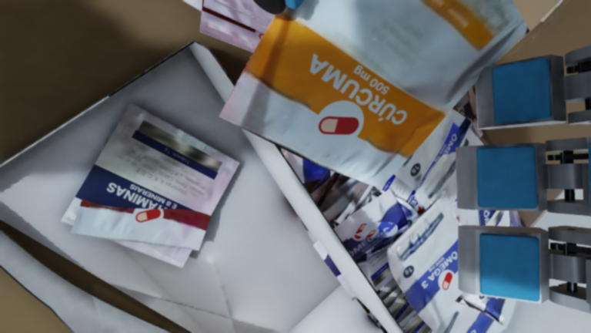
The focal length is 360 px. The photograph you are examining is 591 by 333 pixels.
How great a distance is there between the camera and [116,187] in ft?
0.80

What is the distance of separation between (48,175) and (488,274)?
9.89 inches

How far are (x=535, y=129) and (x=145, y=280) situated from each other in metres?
0.46

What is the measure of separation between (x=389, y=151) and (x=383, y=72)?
40mm

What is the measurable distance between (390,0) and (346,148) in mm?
58

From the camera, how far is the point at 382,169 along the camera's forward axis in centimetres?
16.8

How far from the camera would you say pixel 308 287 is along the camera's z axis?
1.123 ft

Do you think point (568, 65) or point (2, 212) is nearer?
point (568, 65)

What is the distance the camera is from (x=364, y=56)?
13.0cm

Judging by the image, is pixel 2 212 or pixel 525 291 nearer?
pixel 525 291

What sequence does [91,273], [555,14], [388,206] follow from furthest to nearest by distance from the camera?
[555,14] → [388,206] → [91,273]

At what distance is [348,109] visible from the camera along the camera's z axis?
0.462ft

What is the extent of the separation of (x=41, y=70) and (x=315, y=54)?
0.19 meters

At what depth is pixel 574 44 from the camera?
0.44 metres

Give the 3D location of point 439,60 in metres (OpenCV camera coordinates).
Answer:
(0.055, -0.040, 0.138)

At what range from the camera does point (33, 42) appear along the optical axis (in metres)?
0.22

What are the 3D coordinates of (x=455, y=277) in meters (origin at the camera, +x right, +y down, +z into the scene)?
(0.151, 0.105, 0.345)

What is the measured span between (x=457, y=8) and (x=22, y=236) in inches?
10.87

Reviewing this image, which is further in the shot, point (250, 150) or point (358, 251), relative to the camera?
point (358, 251)

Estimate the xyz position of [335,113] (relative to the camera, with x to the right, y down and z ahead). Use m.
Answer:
(0.015, -0.020, 0.141)

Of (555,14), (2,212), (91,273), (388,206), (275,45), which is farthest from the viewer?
(555,14)

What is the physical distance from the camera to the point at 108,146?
239mm

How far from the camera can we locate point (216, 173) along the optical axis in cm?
26.9
